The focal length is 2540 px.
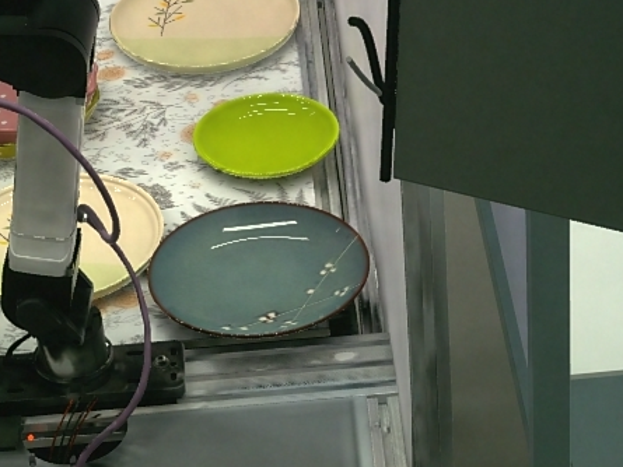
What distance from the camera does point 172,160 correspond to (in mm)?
2636

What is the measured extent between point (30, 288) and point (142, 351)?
6.32 inches

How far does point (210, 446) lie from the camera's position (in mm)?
2274

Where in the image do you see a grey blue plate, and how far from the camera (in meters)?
(220,260), 2.473 meters

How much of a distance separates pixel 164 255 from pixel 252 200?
0.480 feet

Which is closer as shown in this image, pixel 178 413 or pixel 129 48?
pixel 178 413

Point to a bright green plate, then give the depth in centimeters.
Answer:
[233,129], 266.3 centimeters

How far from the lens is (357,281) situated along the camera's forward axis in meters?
2.408

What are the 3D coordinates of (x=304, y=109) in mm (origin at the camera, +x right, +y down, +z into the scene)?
(-7, -130, 2673)

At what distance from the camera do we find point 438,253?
6.210ft

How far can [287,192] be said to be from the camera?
257.8 centimetres

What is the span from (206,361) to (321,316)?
11.5cm

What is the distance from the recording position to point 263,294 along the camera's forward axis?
95.60 inches

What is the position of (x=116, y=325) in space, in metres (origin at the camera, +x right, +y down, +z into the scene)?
(-0.185, 0.087, 2.419)

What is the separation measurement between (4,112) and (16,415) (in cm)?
46.8

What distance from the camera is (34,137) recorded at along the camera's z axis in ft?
7.064

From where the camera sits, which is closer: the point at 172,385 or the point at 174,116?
the point at 172,385

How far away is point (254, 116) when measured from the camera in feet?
8.787

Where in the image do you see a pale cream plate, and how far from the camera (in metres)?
(231, 16), 2.841 metres

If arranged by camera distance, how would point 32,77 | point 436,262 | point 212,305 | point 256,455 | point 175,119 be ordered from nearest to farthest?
point 436,262
point 32,77
point 256,455
point 212,305
point 175,119
